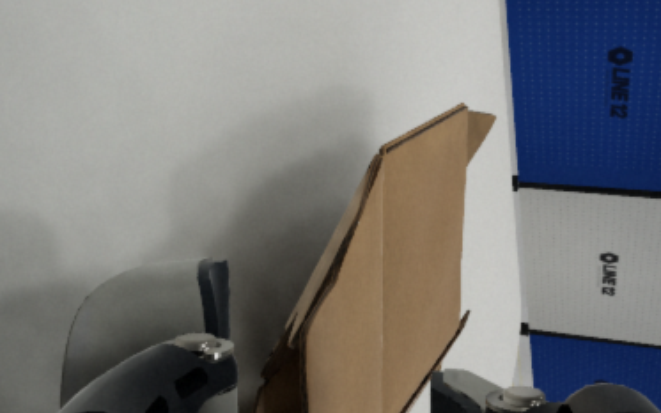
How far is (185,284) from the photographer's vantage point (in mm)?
111

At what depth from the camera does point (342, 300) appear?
17.4 cm

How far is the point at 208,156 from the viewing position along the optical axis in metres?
0.196

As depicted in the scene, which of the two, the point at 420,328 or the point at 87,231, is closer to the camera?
the point at 87,231

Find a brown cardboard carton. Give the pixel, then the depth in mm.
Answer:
(376, 256), 197 mm

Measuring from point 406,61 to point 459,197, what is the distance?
102 millimetres

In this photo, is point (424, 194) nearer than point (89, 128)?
No

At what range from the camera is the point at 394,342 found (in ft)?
0.722

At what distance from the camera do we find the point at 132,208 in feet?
0.551

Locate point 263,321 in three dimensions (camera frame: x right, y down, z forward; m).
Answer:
(-0.019, 0.032, 0.234)

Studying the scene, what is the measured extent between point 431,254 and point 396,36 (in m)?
0.121

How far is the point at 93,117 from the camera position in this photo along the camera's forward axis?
15.4 cm

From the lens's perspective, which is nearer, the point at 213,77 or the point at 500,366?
the point at 213,77

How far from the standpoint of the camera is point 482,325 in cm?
60.8

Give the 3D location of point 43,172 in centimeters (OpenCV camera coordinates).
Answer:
(-4.8, -0.6, 14.2)

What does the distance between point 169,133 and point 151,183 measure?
1.2 cm

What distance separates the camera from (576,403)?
78 mm

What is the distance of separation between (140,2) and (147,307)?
80 millimetres
